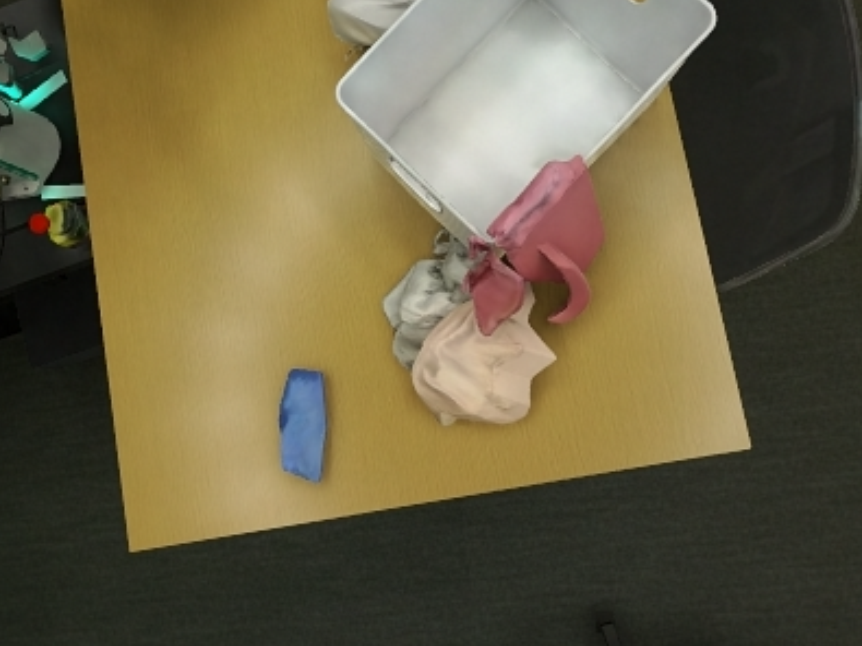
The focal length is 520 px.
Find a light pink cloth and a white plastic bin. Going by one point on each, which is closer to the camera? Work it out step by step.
Light pink cloth: at (470, 378), depth ≈ 68.5 cm
White plastic bin: at (524, 46), depth ≈ 77.2 cm
Comparison: 68.5 < 77.2
Closer to the camera: light pink cloth
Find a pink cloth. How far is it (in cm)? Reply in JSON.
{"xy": [553, 212], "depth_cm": 60.8}
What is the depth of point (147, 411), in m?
0.791
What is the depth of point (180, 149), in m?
0.815
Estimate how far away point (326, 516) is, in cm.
75.5
